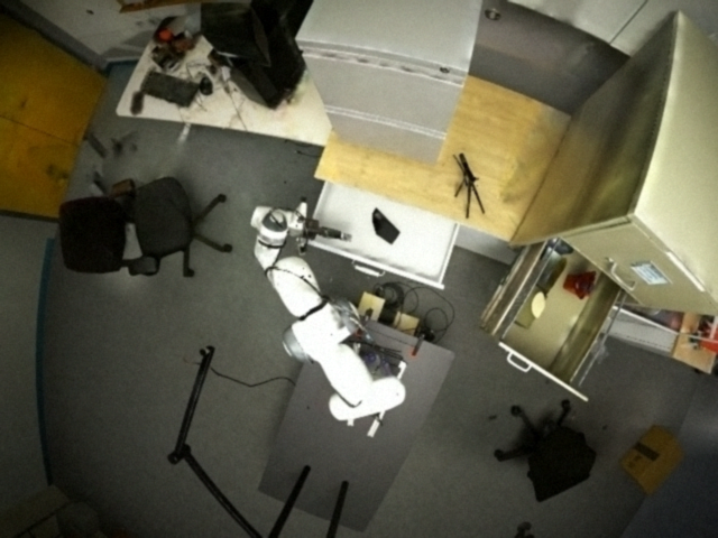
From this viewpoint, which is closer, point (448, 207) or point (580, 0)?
point (580, 0)

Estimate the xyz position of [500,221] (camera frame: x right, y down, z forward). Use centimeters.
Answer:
(54.4, -18.3, 123.5)

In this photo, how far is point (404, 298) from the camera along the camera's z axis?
2089mm

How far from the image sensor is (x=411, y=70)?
66.3 centimetres

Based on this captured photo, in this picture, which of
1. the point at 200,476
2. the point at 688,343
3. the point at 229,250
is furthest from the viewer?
the point at 229,250

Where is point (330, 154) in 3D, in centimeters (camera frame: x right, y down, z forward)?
(-11.4, -45.6, 131.0)

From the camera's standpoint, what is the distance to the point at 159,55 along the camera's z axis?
1.520 m

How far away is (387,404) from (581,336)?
690mm

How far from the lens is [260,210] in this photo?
3.711ft

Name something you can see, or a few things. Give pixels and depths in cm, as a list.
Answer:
- office chair (99,229): 164.0 cm
- beige filing cabinet (657,194): 45.5 cm

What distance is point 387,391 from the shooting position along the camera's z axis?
1.011 m

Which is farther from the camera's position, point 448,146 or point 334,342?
point 448,146

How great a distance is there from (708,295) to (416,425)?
125.7cm

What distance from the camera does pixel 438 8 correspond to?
1.945 ft

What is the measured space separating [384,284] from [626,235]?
168.6 cm

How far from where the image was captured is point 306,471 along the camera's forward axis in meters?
1.417

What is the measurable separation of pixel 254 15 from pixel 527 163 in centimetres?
121.8

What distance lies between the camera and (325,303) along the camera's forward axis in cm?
85.5
